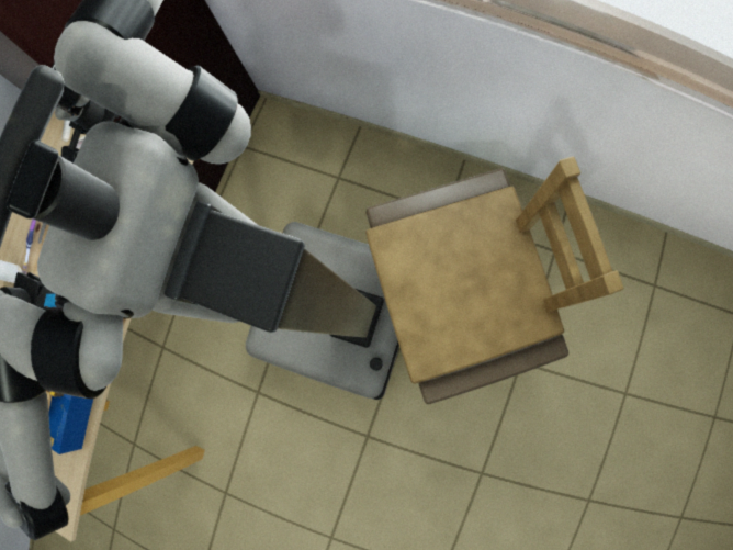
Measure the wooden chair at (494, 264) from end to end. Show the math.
Real size ≈ 51.9 cm
Opposite edges: (467, 178), (528, 371)
Apparent size = √((528 - 467)² + (371 - 178)²) = 202 px
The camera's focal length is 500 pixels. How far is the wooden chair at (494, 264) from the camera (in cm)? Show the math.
Distance from the camera = focal length · real size / apparent size = 500 · 51.9 / 202 = 128.5 cm
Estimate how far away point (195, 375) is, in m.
1.659
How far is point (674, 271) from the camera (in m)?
1.786
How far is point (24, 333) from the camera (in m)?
0.400
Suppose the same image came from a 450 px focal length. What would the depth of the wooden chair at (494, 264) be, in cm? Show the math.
Distance from the camera = focal length · real size / apparent size = 450 · 51.9 / 202 = 115.6 cm
